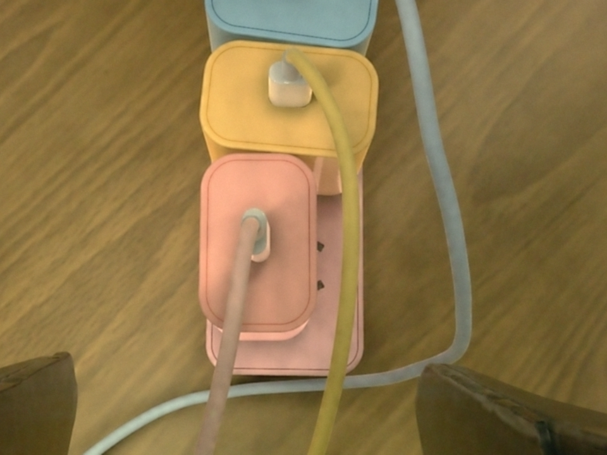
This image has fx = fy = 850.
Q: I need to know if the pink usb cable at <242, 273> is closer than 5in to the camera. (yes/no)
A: no
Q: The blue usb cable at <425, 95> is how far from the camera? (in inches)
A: about 5.9in
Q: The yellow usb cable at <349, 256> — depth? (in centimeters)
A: about 15.2cm
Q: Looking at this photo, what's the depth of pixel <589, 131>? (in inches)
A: about 11.1in
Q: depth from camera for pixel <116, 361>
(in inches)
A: about 10.4in
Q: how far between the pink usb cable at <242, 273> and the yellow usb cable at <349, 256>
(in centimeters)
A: about 2.1cm
